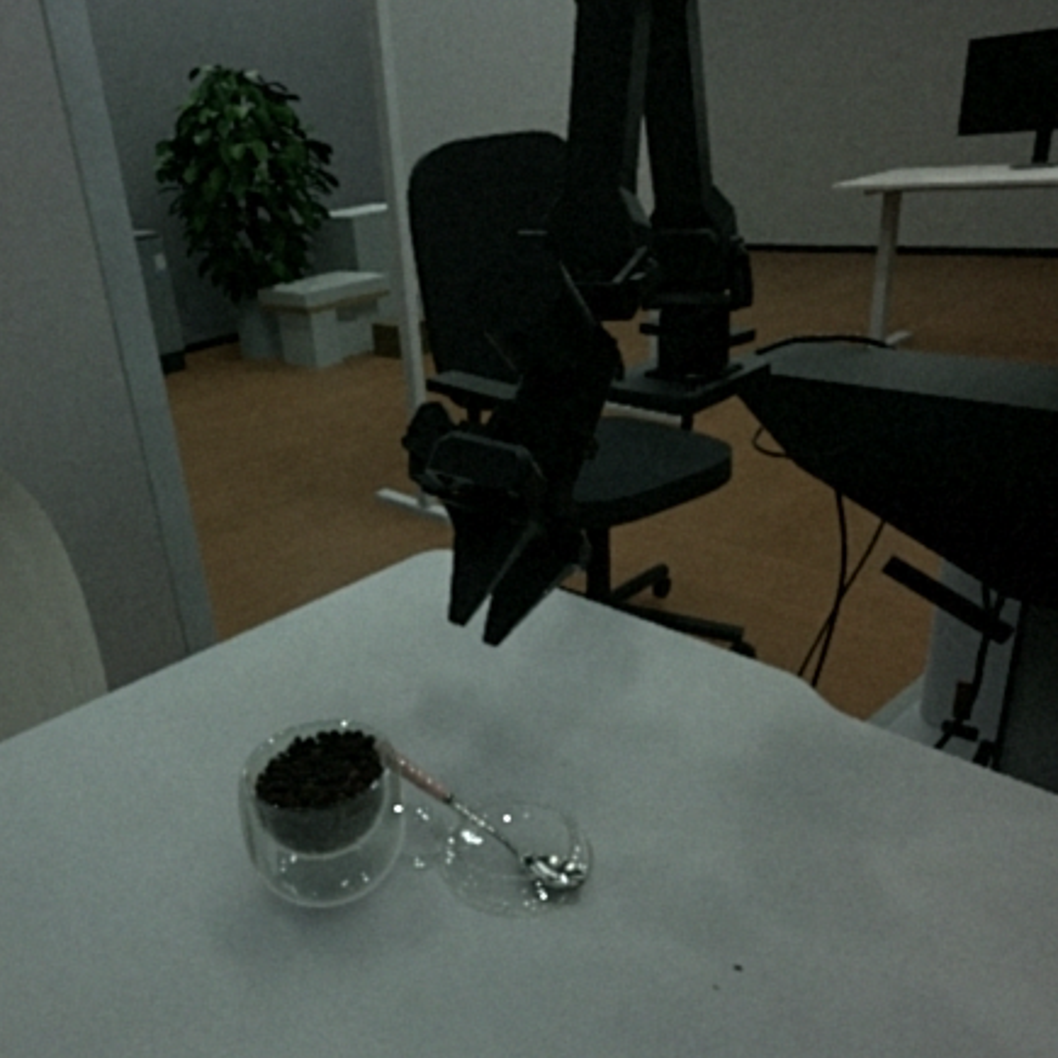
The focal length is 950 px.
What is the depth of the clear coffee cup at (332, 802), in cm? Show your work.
Actual size ≈ 10.6 cm
Endpoints: (301, 725), (368, 892)
Apparent size = sqrt((368 - 301)^2 + (892 - 725)^2) = 180 px
Distance = focal length * actual size / apparent size = 950 * 10.6 / 180 = 55.9 cm
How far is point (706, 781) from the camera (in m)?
0.612
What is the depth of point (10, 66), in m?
1.479
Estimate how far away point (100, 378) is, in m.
1.698
